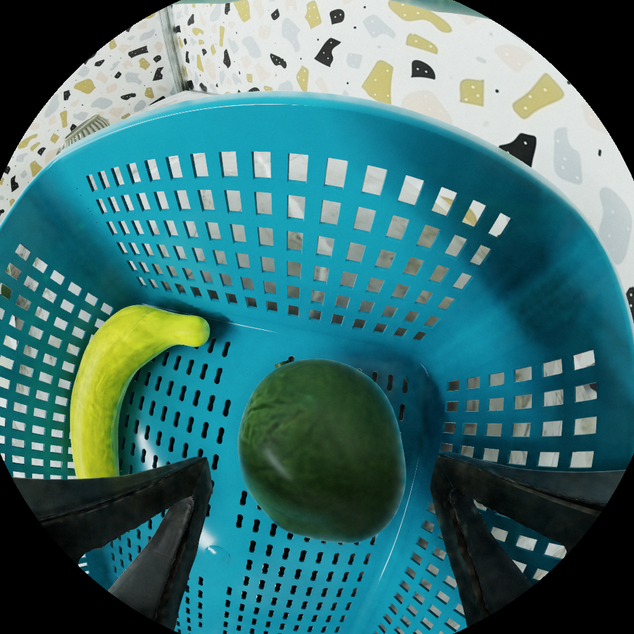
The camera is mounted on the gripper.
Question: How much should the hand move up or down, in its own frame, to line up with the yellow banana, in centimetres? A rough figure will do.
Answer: 2 centimetres up

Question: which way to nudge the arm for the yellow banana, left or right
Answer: Left

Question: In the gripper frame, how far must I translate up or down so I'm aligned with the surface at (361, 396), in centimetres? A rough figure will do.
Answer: 3 centimetres up

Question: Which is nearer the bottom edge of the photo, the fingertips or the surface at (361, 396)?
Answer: The fingertips

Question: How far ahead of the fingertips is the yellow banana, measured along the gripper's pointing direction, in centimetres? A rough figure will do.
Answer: 2 centimetres

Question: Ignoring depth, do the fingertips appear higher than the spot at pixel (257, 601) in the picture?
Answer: Yes

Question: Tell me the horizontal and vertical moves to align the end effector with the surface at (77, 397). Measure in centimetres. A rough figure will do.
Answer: 13 centimetres left; 1 centimetre up

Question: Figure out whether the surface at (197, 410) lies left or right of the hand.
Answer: Left

